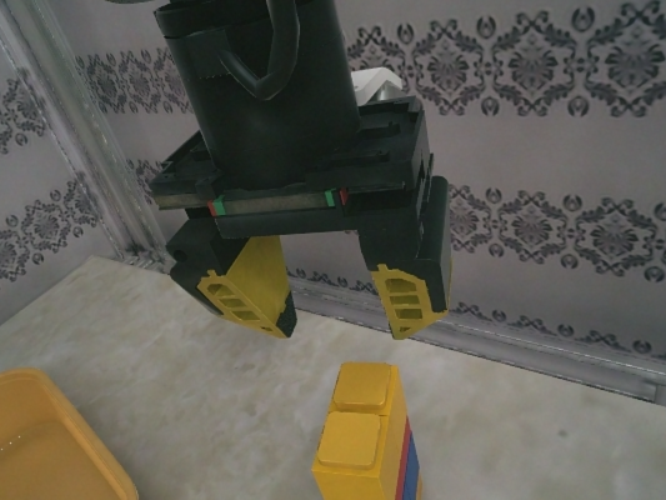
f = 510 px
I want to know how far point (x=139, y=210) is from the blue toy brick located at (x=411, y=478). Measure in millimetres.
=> 560 millimeters
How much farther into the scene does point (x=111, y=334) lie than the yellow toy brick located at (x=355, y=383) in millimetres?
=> 278 millimeters
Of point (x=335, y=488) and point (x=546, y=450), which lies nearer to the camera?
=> Point (x=335, y=488)
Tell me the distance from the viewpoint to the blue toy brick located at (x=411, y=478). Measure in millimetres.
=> 298 millimeters
